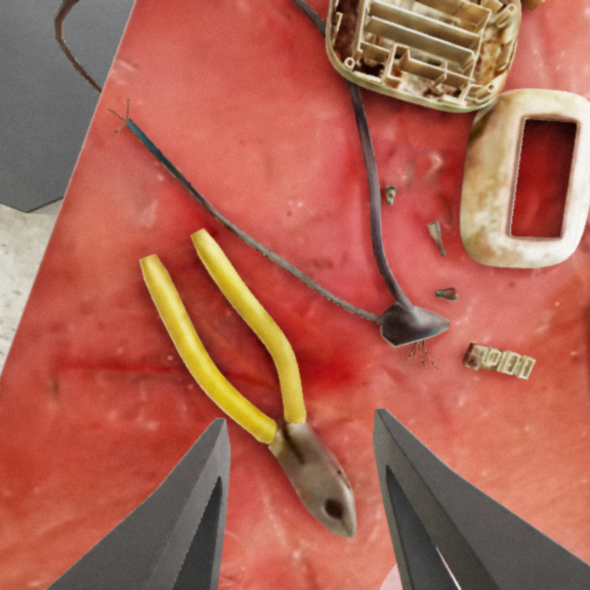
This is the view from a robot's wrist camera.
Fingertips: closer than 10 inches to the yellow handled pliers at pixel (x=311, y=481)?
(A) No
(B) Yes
(B)

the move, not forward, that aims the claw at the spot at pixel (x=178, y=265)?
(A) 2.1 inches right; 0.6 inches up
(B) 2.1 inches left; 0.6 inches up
(B)

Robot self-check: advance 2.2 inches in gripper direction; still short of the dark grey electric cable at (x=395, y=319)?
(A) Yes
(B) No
(A)

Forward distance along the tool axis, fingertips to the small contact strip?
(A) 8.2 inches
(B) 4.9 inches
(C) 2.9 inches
(C)

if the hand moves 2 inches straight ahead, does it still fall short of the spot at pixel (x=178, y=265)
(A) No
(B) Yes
(B)

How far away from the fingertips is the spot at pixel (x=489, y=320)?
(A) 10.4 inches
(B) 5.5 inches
(B)

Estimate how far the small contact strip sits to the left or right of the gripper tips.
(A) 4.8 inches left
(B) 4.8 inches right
(B)

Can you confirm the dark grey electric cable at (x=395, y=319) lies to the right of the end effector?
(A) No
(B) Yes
(B)

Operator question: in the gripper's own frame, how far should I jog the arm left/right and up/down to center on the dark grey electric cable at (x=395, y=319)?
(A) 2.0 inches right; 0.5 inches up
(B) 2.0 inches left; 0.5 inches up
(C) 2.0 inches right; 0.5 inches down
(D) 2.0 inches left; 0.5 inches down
(C)

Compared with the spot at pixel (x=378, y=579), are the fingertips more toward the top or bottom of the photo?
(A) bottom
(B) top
(B)

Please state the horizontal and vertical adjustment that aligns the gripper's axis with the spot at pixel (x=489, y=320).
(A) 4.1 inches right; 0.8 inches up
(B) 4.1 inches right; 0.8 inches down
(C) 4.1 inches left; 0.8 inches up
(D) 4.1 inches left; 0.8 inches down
(B)

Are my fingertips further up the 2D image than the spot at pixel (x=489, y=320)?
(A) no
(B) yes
(A)

